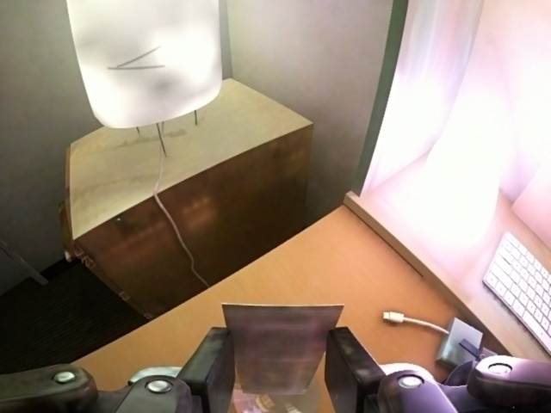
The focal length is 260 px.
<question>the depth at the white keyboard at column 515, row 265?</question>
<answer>about 242 millimeters</answer>
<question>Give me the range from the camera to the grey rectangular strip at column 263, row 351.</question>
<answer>about 84 millimeters</answer>
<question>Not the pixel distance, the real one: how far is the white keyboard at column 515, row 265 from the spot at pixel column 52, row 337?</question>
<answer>about 1632 millimeters</answer>
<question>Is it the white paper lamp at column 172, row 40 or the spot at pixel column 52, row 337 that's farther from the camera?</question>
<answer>the spot at pixel column 52, row 337</answer>
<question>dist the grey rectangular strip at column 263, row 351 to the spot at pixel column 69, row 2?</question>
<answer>about 494 millimeters</answer>
